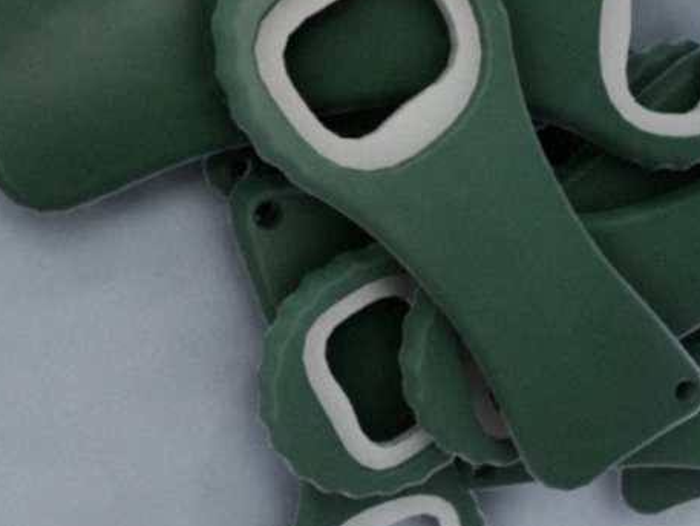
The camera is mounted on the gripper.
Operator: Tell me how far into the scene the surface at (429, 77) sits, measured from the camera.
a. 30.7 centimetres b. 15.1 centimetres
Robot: b
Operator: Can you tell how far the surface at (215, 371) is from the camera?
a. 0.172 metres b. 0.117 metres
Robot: a
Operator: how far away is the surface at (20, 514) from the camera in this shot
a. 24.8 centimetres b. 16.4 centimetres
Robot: b
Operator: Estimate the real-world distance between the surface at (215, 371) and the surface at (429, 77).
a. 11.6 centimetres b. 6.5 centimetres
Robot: b
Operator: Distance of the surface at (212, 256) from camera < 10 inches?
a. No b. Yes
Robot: b
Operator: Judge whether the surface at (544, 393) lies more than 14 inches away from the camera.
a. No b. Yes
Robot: a
